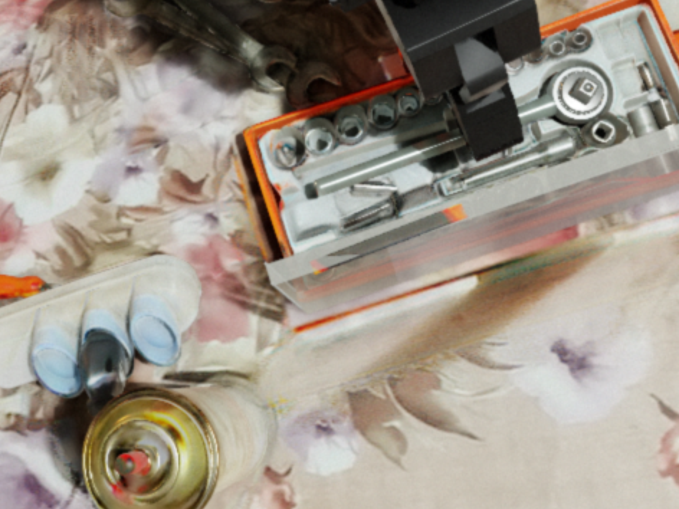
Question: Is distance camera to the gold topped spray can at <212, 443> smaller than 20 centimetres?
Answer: No.

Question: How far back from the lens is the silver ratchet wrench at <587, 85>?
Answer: 54.5 centimetres.

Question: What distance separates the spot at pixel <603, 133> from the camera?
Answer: 58.0 centimetres.

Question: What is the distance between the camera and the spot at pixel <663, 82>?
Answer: 57.0 centimetres.

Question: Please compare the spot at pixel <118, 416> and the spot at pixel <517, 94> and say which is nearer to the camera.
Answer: The spot at pixel <118, 416>.

